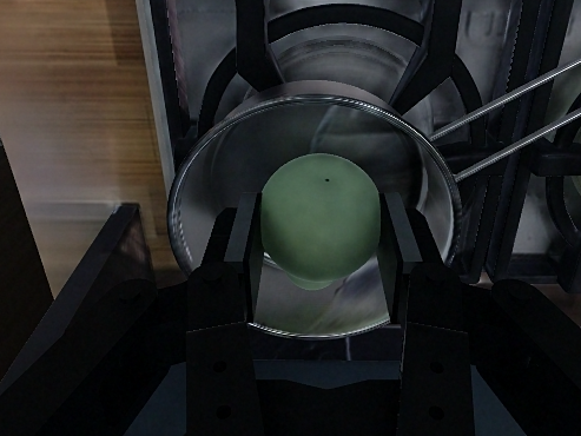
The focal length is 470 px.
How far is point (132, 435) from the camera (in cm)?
16.6
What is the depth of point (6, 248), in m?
0.547
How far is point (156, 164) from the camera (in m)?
0.214
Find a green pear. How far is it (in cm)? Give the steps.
Position in the image: (311, 236)
Endpoints: (260, 221), (380, 221)
Span in pixels = 380 - 260 = 120 px
True span ≈ 3.7 cm
Distance from the camera = focal length * true span / span in pixels = 470 * 3.7 / 120 = 14.5 cm
